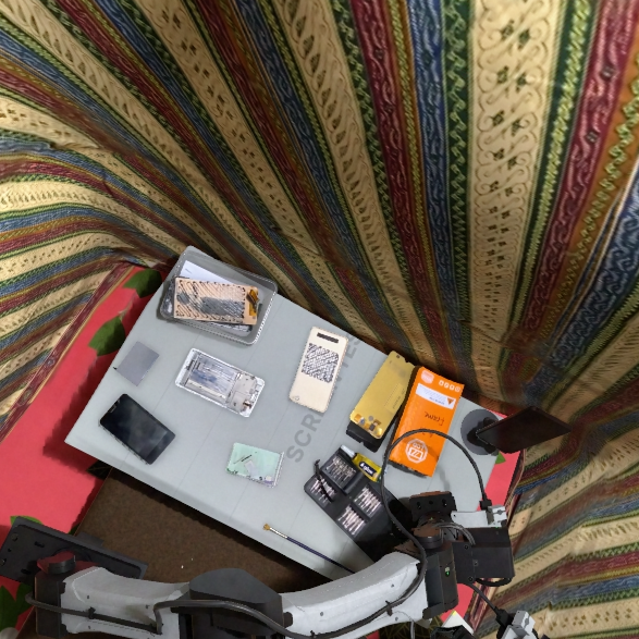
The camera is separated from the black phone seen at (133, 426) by 80.7 centimeters.
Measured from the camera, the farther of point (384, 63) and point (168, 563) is point (168, 563).
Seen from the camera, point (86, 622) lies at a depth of 60.9 centimeters.
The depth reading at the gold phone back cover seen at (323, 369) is 88.7 centimeters.
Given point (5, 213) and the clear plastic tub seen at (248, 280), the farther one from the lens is the clear plastic tub seen at (248, 280).
